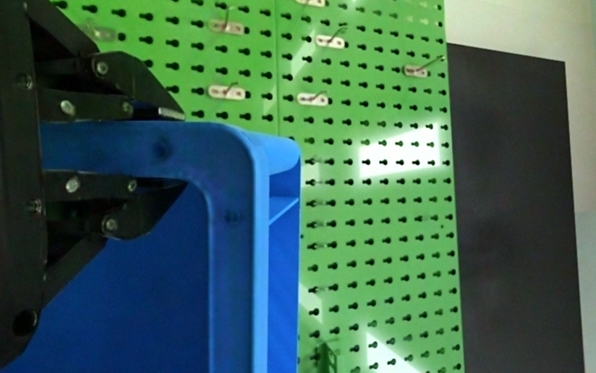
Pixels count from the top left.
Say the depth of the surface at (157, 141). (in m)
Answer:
0.125 m
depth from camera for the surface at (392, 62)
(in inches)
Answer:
34.7 in
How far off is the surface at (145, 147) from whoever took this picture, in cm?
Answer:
12.6 cm
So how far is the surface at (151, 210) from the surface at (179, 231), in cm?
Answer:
10.8 cm
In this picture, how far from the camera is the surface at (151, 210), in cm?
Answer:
13.4 cm
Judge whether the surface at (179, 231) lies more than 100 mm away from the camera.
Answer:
yep
